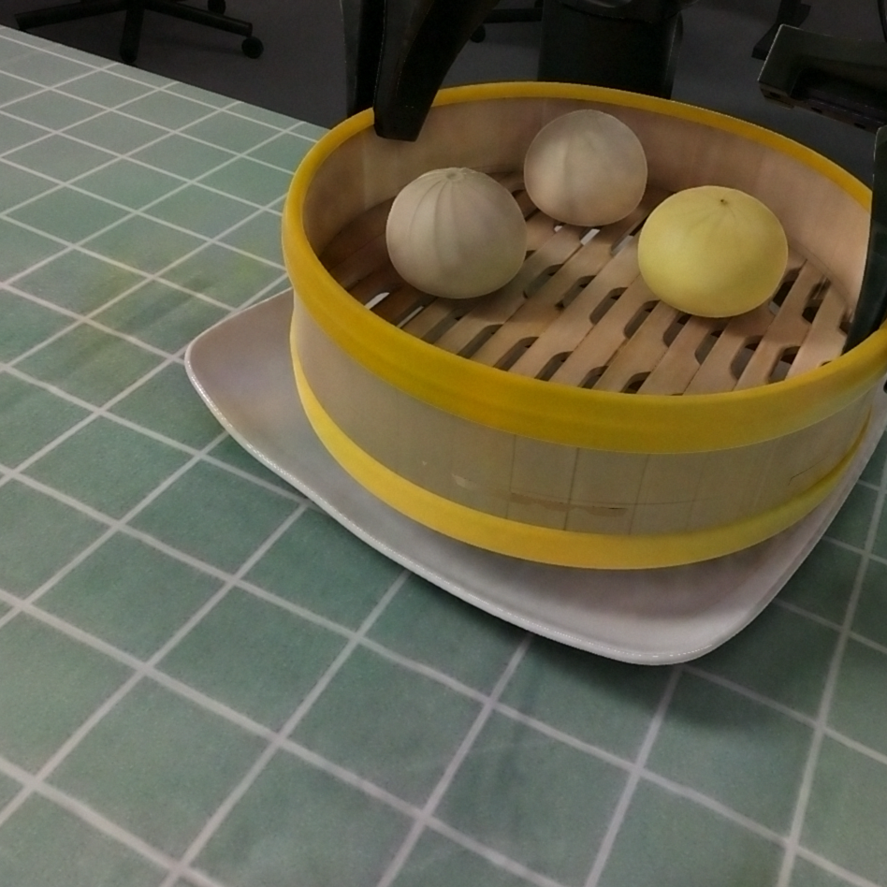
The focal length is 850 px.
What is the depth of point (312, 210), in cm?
30.3
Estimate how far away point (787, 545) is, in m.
0.30
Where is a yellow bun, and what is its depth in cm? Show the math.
Location: (689, 263)
Edge pixels: (638, 251), (787, 251)
Apparent size = 787 - 638 = 149 px
True size ~ 5.4 cm
Distance from the camera = focal length * true size / apparent size = 850 * 5.4 / 149 = 30.8 cm
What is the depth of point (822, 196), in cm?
34.8
